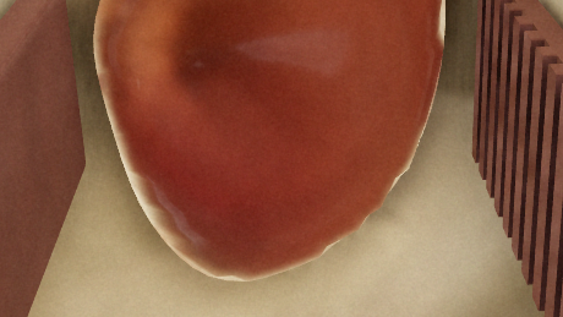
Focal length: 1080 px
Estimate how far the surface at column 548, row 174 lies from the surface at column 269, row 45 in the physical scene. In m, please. 0.038
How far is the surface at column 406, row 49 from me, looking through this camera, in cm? 10.1
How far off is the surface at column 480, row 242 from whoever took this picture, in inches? 5.2
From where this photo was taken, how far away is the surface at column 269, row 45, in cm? 10.7
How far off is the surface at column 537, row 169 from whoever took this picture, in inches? 3.2
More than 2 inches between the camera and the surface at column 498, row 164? Yep
